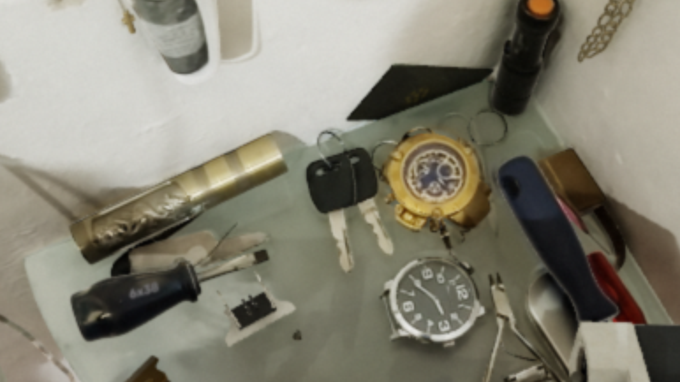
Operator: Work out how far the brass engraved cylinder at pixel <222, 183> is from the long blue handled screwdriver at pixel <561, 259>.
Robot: The brass engraved cylinder at pixel <222, 183> and the long blue handled screwdriver at pixel <561, 259> are 17.1 centimeters apart.
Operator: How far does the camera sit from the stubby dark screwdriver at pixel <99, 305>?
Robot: In camera coordinates, the stubby dark screwdriver at pixel <99, 305> has a depth of 37.6 centimeters.
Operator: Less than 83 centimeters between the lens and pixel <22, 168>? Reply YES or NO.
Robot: YES
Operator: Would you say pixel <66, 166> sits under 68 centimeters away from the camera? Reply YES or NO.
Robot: YES
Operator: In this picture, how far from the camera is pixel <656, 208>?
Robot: From the look of it, pixel <656, 208> is 37.7 centimeters from the camera.
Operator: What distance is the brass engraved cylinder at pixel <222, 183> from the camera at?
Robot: The depth of the brass engraved cylinder at pixel <222, 183> is 40.7 centimeters.
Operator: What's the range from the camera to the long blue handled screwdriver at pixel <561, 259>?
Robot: The distance from the camera to the long blue handled screwdriver at pixel <561, 259> comes out to 38.3 centimeters.
